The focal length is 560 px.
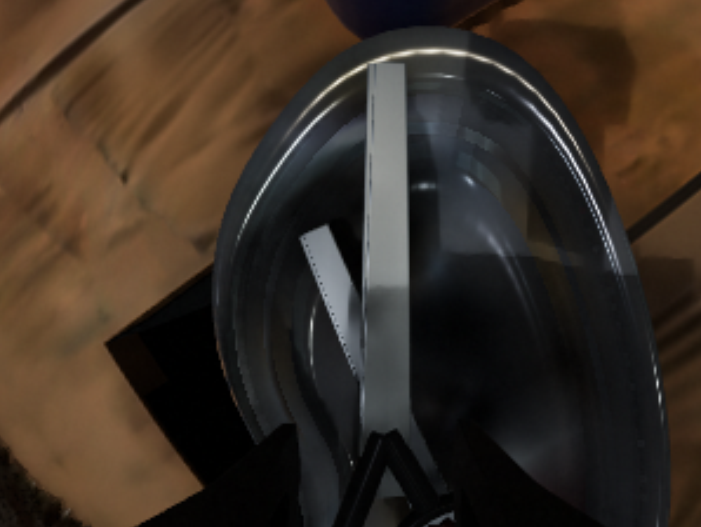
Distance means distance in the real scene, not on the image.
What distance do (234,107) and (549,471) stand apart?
0.531 ft

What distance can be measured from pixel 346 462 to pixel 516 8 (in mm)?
162

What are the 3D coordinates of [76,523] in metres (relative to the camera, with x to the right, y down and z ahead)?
(-0.109, 0.104, 0.187)

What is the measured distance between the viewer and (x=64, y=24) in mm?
180

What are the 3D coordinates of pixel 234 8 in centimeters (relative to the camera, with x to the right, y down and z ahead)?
(-4.1, -8.7, 17.4)

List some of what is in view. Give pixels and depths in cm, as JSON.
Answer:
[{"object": "black-handled scissors", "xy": [394, 469], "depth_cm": 13.9}]

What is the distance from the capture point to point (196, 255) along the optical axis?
0.589ft

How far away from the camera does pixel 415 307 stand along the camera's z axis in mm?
172

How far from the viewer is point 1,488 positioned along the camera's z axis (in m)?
0.185

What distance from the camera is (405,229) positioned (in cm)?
13.6

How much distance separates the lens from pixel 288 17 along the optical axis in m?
0.173

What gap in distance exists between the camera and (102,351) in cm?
18.5

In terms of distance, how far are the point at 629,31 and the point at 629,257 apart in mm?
88

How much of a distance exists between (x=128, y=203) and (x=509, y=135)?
0.126m

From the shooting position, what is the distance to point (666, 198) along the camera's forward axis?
0.546ft
